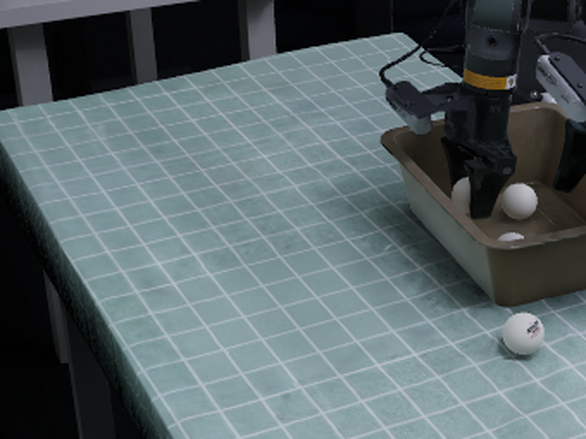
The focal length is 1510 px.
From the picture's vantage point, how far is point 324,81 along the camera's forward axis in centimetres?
206.6

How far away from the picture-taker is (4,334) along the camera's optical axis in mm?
2923

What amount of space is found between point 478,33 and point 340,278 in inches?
11.55

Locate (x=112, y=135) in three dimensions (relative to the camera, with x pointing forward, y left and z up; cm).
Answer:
(193.9, 22.2, 10.5)

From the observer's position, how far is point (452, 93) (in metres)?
1.600

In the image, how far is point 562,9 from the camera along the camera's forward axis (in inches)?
73.56

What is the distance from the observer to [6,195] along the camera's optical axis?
198.9 centimetres

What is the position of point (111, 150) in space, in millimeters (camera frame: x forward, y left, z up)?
(1897, 219, 84)

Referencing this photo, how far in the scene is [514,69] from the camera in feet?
5.145

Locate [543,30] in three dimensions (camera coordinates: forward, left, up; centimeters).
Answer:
(188.4, -31.4, 23.9)

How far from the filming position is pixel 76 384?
2138 mm

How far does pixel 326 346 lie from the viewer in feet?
4.857

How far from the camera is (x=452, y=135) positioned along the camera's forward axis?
1595 mm
